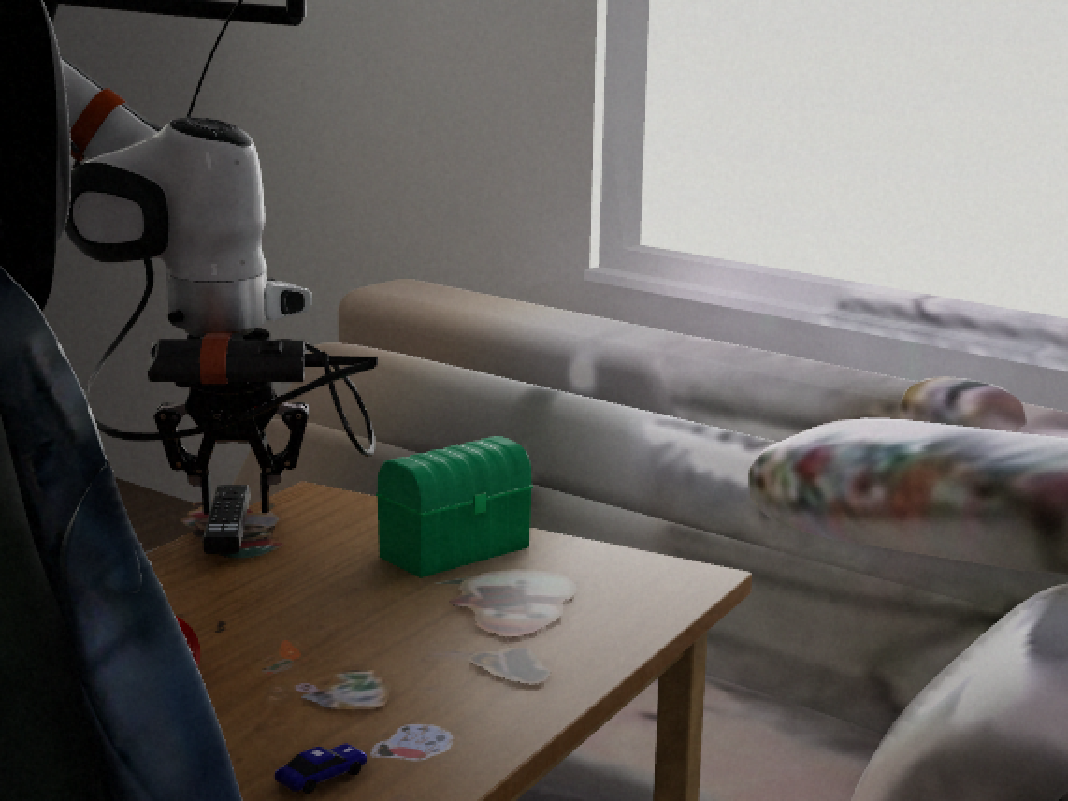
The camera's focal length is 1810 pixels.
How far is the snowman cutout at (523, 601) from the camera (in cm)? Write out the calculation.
Real size ≈ 9.3 cm
Edge pixels: (465, 607), (570, 597)
Apparent size = √((570 − 465)² + (607 − 597)²) = 105 px
Distance = focal length × real size / apparent size = 1810 × 9.3 / 105 = 160.3 cm
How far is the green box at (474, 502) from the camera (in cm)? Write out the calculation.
Real size ≈ 14.4 cm
Edge pixels: (378, 524), (531, 490)
Apparent size = √((531 − 378)² + (524 − 490)²) = 157 px
Distance = focal length × real size / apparent size = 1810 × 14.4 / 157 = 166.0 cm
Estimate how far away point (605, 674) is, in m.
1.44
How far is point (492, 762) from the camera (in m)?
1.29
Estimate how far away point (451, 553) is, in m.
1.63
